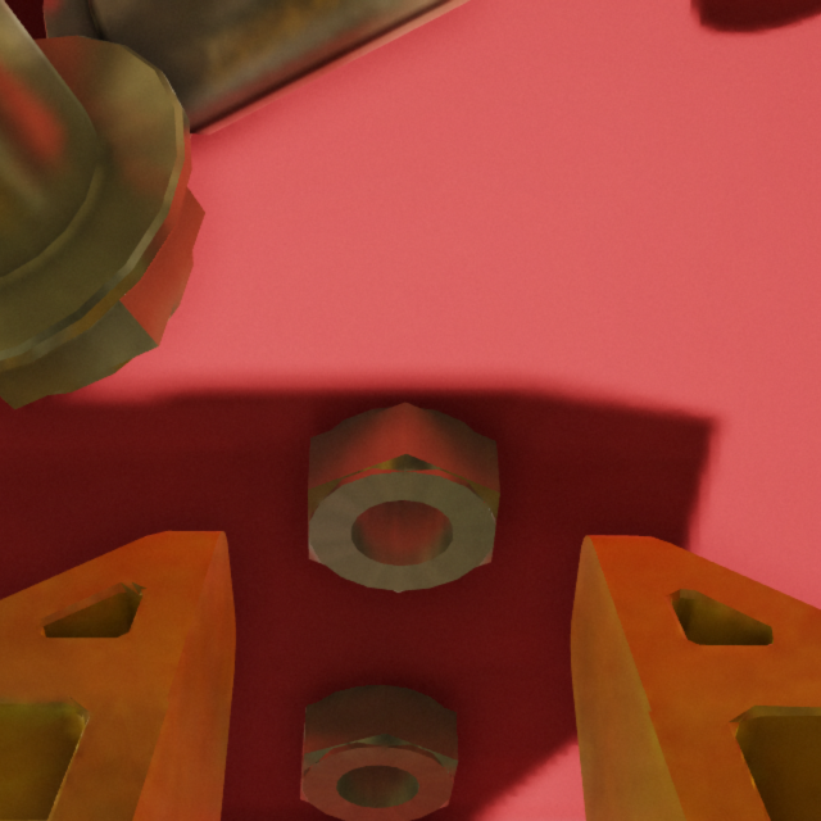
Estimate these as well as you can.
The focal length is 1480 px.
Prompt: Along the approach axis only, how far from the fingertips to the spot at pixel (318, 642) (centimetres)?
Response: It's 1.0 centimetres.

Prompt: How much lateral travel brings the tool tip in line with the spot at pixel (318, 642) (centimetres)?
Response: Something like 0.7 centimetres to the left.

